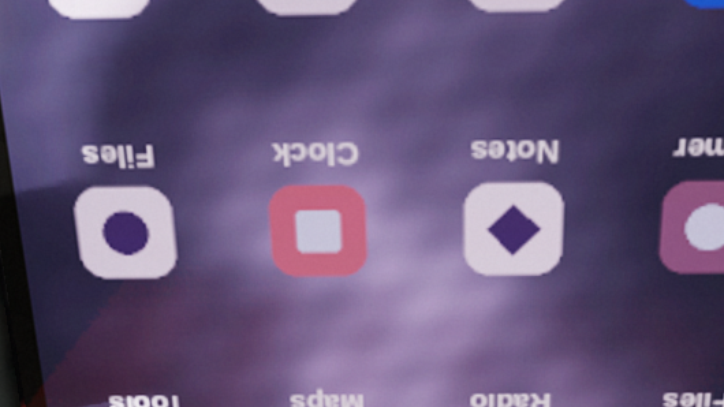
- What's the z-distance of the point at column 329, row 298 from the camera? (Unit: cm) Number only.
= 8.8
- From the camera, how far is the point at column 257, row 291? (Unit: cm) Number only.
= 8.8
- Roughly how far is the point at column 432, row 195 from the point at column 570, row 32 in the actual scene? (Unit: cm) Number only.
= 1.8
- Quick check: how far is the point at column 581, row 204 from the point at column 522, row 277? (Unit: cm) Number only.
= 0.8
